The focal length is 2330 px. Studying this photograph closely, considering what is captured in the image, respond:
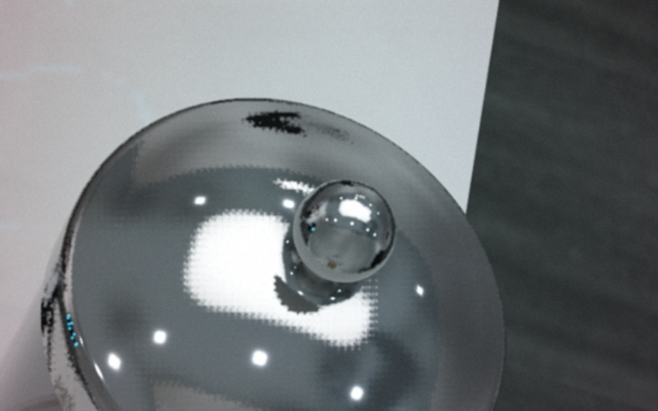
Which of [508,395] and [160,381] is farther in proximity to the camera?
[508,395]

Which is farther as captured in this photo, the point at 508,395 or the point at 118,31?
the point at 508,395

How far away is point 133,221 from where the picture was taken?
2.030 feet

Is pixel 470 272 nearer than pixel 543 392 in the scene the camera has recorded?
Yes

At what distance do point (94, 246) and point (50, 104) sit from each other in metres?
0.623

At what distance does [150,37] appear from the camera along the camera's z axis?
127.2cm

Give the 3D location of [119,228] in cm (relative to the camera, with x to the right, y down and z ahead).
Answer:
(-5.6, 0.6, 61.9)

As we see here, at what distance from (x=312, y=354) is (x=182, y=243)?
4.5 cm

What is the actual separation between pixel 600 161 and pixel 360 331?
64.81 inches

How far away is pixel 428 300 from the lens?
2.063 ft

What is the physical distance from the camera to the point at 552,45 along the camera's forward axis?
2.283 meters

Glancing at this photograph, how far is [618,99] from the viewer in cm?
228.0

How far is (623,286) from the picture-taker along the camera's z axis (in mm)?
2179

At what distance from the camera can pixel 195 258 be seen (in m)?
0.610

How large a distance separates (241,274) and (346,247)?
0.118 ft

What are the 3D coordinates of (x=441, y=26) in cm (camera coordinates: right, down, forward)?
(6.5, -10.3, 134.2)

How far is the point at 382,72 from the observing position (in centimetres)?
131.3

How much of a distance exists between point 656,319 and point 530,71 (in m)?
0.275

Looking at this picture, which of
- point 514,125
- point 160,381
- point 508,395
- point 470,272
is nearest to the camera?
point 160,381

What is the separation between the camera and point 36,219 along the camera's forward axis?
1197 mm

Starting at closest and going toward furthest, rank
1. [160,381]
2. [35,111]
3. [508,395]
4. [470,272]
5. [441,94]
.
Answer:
[160,381] < [470,272] < [35,111] < [441,94] < [508,395]

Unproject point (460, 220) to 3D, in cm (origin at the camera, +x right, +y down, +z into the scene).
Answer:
(3.7, 0.4, 66.1)

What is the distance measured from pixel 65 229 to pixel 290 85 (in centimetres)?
66.9
